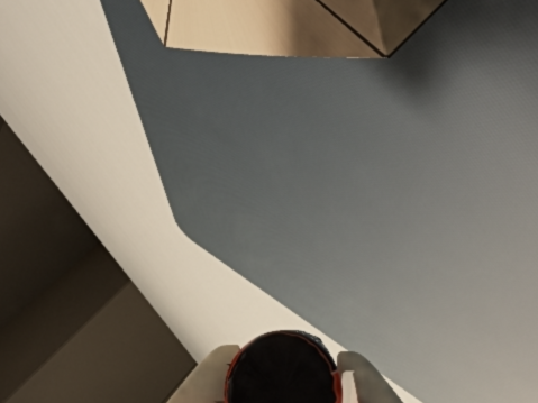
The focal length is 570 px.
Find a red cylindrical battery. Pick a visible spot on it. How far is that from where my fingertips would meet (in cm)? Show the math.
Where the fingertips would meet: pixel (262, 353), depth ~ 12.3 cm
Red cylindrical battery: pixel (303, 387), depth ~ 8.9 cm
Ahead = object depth - fingertip depth = 8.9 - 12.3 = -3.4 cm
Right of the fingertips ~ 0.7 cm
Down from the fingertips ~ -0.7 cm
Straight-line distance = sqrt(ahead**2 + right**2 + down**2) = sqrt((-3.4)**2 + 0.7**2 + (-0.7)**2) = 3.5 cm
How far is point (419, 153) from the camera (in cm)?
15.4
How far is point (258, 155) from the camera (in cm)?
21.2
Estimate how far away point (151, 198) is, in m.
0.333
